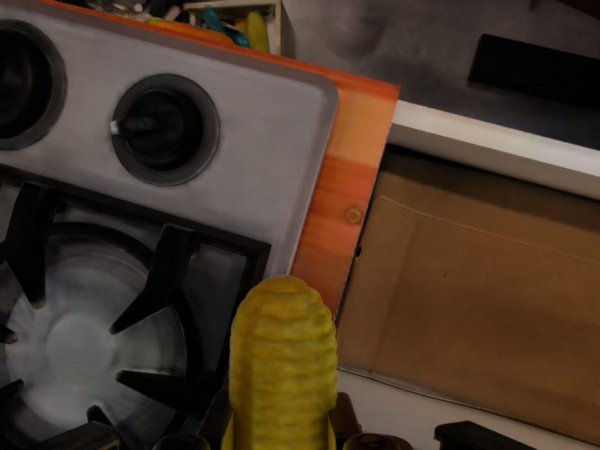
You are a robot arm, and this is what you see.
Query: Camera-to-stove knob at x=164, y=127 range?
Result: Its depth is about 7.5 inches.
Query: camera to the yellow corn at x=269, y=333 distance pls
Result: The yellow corn at x=269, y=333 sits about 4.6 inches away.
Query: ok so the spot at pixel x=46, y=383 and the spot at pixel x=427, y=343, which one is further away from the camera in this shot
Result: The spot at pixel x=427, y=343 is more distant.
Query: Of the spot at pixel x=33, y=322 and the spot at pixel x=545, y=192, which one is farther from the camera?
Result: My answer is the spot at pixel x=545, y=192.
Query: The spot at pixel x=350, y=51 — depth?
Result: Roughly 29.8 inches from the viewpoint.
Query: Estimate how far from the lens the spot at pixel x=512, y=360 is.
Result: The camera is 11.6 inches from the spot at pixel x=512, y=360.
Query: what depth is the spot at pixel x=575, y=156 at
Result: Roughly 8.3 inches from the viewpoint.
